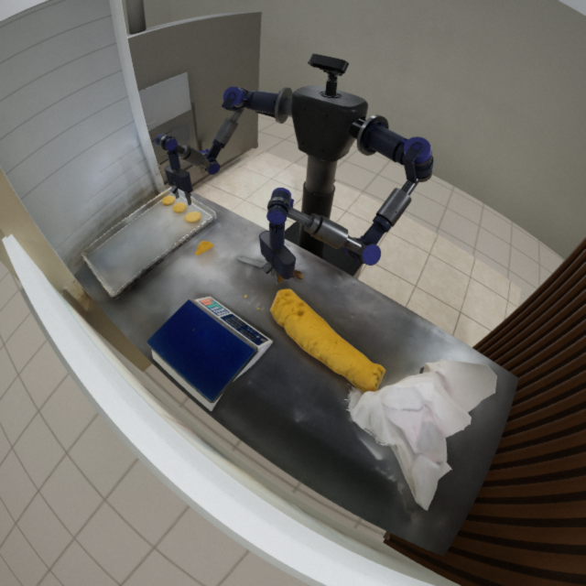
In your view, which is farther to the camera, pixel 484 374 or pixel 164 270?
pixel 164 270

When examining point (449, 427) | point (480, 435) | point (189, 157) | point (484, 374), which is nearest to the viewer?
point (449, 427)

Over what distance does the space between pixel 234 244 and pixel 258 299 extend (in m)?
0.326

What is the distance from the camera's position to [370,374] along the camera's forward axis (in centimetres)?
96.5

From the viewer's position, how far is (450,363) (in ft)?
3.318

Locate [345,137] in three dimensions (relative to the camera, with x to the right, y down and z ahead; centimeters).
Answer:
(20.6, -60.8, 104.9)

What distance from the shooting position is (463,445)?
0.864 metres

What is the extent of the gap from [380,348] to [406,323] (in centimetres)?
16.5

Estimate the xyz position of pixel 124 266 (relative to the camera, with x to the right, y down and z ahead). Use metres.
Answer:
(-0.768, -0.119, 1.205)

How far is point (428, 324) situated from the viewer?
1.142 m

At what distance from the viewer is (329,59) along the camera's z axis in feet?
2.759

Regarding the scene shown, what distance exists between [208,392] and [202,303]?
0.350m

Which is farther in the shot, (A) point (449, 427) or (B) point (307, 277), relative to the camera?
(B) point (307, 277)

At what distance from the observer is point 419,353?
106.9 cm

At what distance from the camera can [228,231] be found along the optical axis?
138.3cm

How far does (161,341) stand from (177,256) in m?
0.487

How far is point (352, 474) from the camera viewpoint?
2.705 feet
